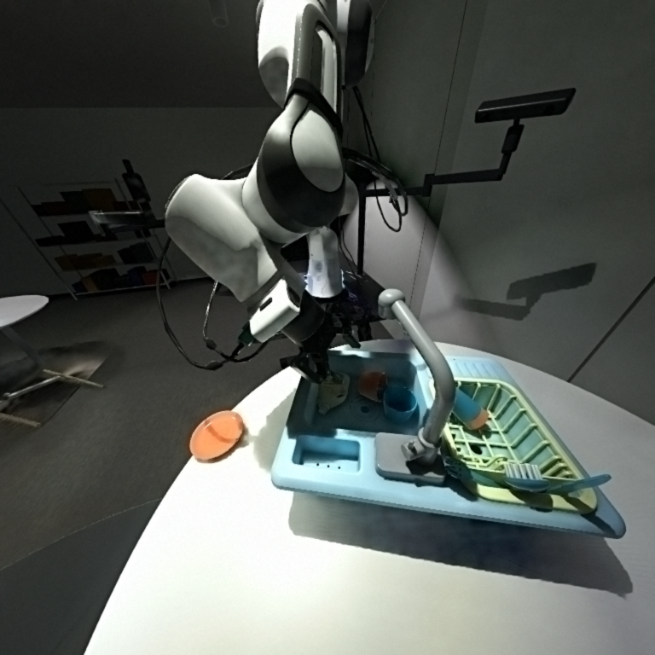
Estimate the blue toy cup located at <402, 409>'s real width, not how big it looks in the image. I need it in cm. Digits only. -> 6.3
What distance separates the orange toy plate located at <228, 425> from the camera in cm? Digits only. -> 43.3
